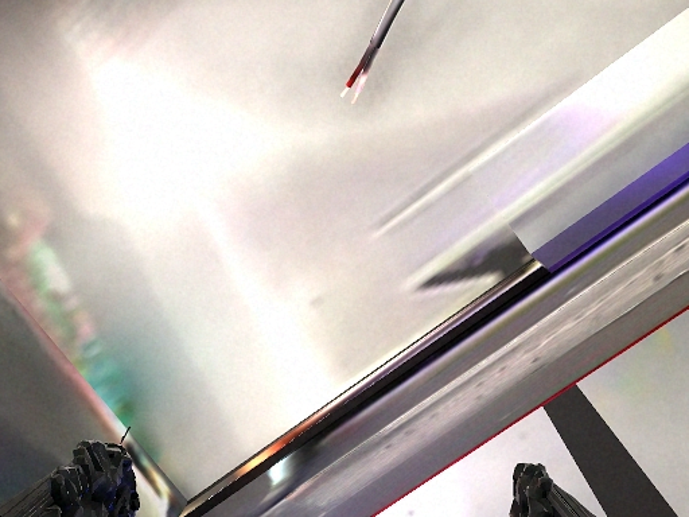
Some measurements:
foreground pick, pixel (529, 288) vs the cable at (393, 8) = cable at (393, 8)
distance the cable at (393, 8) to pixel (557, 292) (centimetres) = 10.4
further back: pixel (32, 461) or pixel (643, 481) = pixel (643, 481)
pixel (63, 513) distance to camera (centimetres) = 7.4
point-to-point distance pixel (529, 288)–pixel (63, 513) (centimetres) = 16.7
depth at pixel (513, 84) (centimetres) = 20.6
